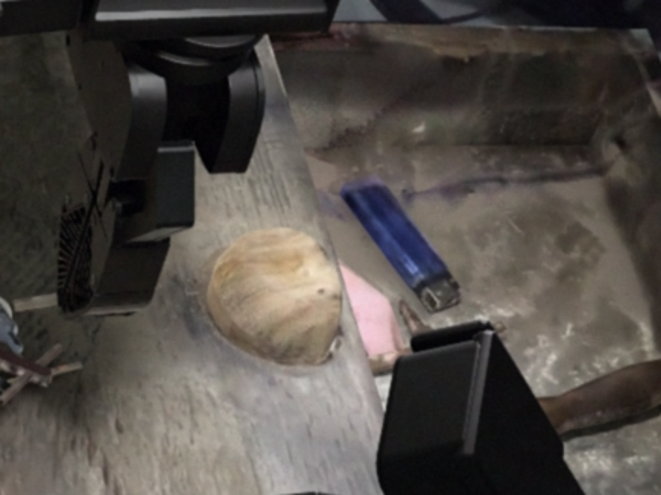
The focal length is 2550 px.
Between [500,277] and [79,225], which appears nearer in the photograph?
[79,225]

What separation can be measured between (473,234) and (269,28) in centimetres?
47.3

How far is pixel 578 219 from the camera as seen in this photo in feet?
4.63

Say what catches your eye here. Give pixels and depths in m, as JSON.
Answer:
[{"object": "blue lighter", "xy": [400, 242], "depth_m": 1.347}]

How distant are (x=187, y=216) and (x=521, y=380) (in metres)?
0.37

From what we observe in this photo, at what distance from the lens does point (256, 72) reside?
3.088ft

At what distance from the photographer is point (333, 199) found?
4.494ft

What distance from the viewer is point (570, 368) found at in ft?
4.39

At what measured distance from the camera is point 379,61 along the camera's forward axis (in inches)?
53.49

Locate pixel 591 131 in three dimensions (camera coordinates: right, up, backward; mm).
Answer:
(148, 66, -1445)

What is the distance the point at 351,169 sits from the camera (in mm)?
1388

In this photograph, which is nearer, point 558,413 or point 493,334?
point 493,334

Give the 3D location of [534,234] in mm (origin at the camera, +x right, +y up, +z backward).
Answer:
(111, 7, -1395)

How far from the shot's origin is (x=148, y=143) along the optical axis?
935 millimetres

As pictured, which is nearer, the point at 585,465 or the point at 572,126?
the point at 585,465

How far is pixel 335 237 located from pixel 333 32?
0.11 metres

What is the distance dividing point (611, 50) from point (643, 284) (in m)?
0.13

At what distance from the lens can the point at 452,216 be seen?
1.39 meters
